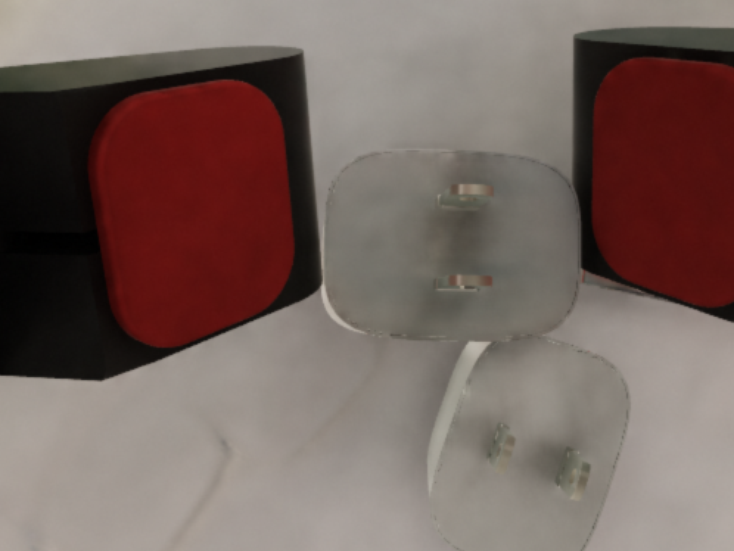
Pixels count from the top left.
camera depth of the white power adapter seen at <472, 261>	138 mm
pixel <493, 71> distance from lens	206 mm
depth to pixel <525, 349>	156 mm
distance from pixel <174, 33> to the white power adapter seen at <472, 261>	110 mm
